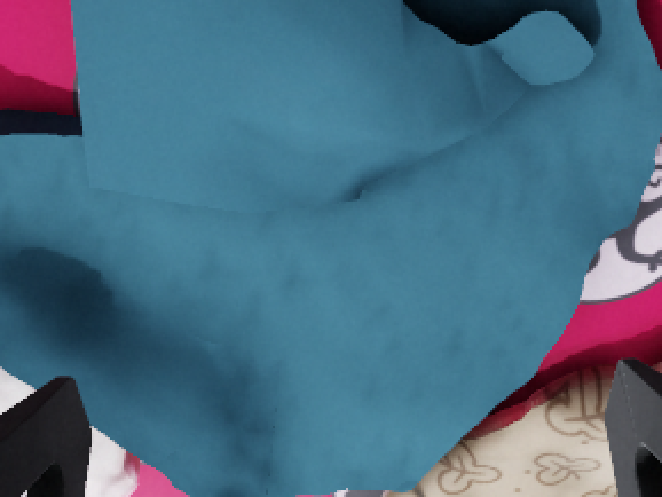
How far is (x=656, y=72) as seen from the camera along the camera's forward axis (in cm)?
29.5

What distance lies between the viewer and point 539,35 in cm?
27.5

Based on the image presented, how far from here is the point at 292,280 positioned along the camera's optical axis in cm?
40.7

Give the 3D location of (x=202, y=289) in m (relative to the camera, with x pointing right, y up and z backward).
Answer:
(-0.074, -0.024, -0.420)

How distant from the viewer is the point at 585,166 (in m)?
0.332

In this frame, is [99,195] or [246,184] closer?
[246,184]

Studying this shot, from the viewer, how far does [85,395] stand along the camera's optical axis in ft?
1.357

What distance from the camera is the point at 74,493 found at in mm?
109

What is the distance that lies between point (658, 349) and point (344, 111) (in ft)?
0.855

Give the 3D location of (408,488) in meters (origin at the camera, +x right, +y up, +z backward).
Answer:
(0.054, -0.166, -0.486)

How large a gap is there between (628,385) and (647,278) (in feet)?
1.008

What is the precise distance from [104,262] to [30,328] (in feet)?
0.195

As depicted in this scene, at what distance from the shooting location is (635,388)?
10.4cm

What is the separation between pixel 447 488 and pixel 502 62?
0.315 meters

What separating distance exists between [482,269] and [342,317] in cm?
8.4

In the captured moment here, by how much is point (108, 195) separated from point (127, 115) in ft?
0.317

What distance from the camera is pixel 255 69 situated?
28.3 centimetres

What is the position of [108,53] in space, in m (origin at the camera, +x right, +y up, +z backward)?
(-0.093, 0.081, -0.289)

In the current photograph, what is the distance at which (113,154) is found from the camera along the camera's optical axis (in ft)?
1.059
